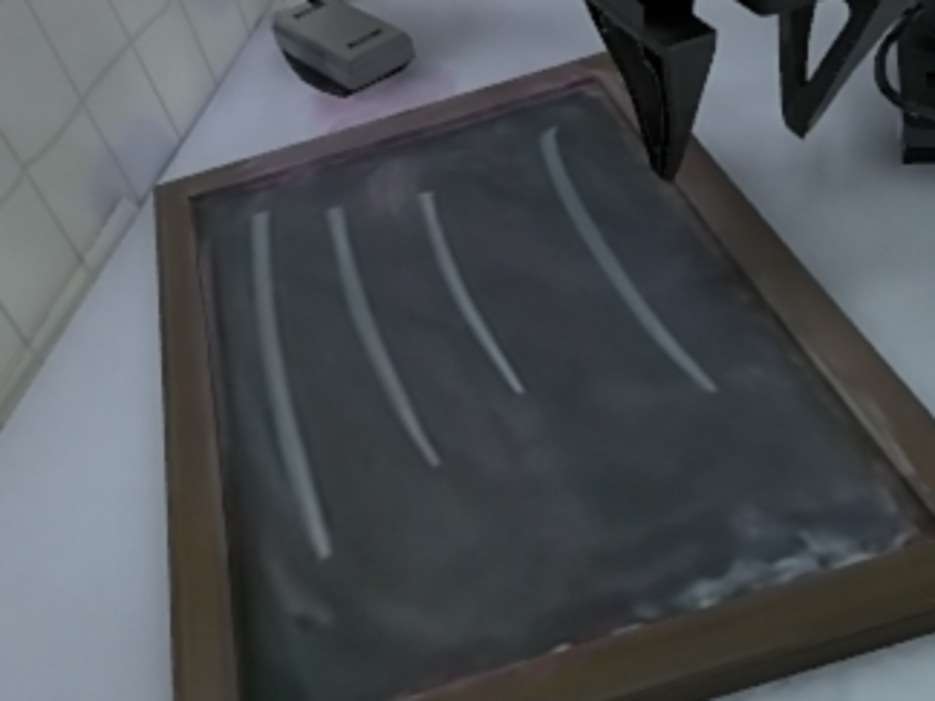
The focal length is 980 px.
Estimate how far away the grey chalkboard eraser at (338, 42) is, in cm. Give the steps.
Actual span ~ 7.4 cm
Edge pixels: (291, 66), (384, 20)
Span in pixels = sqrt((384 - 291)**2 + (66 - 20)**2) = 104 px
Depth = focal length * actual span / span in pixels = 980 * 7.4 / 104 = 69.7 cm
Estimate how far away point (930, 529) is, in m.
0.333
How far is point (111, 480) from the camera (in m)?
0.446
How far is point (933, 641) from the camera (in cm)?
31.9
